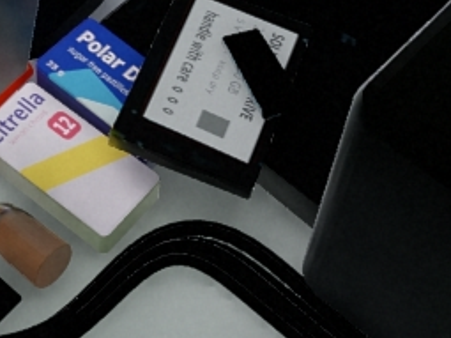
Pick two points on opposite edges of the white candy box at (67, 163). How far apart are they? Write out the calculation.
Actual size ≈ 4.6 cm
Endpoints: (36, 203), (95, 128)
Size in pixels = √((95 - 36)² + (203 - 128)²) = 95 px
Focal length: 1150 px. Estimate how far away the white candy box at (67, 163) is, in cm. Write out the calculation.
Distance = focal length · actual size / size in pixels = 1150 · 4.6 / 95 = 55.7 cm
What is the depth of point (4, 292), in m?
0.53
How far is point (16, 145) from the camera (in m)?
0.56
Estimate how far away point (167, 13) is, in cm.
57.6
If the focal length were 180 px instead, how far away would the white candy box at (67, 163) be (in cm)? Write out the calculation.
Distance = focal length · actual size / size in pixels = 180 · 4.6 / 95 = 8.7 cm
